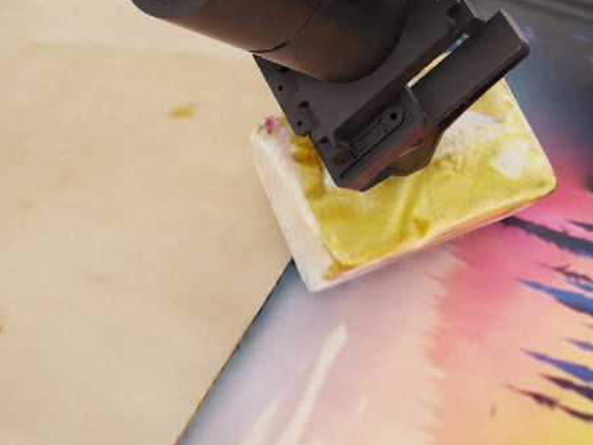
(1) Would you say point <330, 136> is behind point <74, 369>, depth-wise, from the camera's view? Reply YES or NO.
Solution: NO
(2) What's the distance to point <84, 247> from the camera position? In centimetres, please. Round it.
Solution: 56 centimeters
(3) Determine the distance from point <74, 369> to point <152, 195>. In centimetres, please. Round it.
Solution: 12 centimeters
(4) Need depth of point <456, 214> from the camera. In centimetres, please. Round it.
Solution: 52 centimeters
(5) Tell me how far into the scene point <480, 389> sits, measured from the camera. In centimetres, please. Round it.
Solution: 50 centimeters
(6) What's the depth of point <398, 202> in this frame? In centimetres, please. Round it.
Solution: 51 centimeters
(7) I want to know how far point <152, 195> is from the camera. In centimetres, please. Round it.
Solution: 59 centimeters
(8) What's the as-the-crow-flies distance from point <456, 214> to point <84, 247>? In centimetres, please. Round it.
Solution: 19 centimeters
